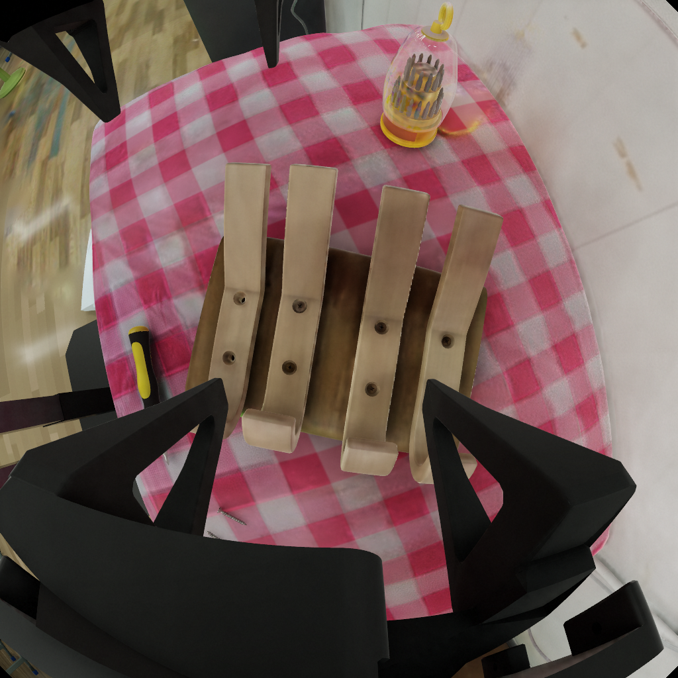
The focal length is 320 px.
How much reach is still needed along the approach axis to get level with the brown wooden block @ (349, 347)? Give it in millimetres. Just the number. 82
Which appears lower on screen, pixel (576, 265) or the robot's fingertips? The robot's fingertips.
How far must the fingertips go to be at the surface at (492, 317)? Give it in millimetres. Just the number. 184
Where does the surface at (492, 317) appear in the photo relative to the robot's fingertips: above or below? Above.
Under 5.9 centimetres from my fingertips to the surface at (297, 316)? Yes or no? No.
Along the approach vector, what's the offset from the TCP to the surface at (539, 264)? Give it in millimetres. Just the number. 150
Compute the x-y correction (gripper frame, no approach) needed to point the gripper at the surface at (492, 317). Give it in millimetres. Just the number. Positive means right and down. 129, 27
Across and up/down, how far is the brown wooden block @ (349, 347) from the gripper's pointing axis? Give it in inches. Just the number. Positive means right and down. 0.5, 1.1
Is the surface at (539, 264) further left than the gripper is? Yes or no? No.
